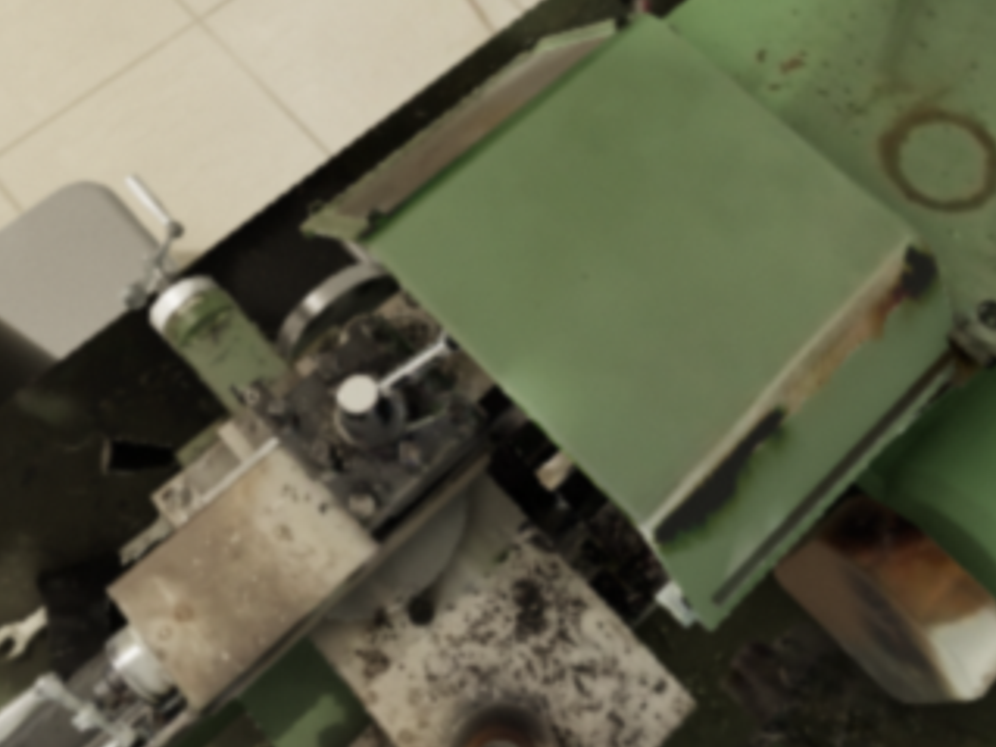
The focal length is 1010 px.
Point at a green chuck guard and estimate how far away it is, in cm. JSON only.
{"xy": [735, 279], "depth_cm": 31.3}
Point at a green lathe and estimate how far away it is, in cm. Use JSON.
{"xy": [907, 26], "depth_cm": 38.8}
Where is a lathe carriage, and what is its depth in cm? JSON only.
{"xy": [307, 501], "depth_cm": 44.9}
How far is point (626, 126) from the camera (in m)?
0.34
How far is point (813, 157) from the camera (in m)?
0.33
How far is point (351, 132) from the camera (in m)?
1.74
